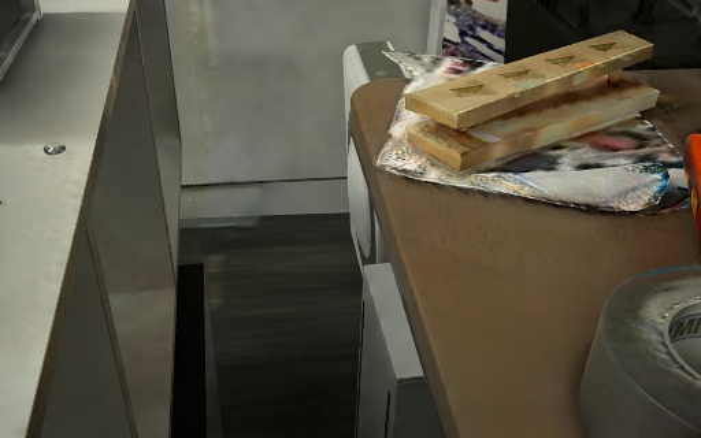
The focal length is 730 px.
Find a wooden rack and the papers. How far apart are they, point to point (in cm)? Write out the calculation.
Wooden rack: at (579, 81), depth: about 52.6 cm
Papers: at (609, 179), depth: about 47.5 cm
Offset across the image: about 7.4 cm
Depth offset = 52.6 - 47.5 = 5.1 cm
Total distance = sqrt(offset across the image^2 + depth offset^2) = sqrt(7.4^2 + 5.1^2) = 9.0 cm
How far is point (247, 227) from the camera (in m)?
1.75
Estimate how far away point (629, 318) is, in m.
0.32
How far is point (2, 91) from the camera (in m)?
0.41
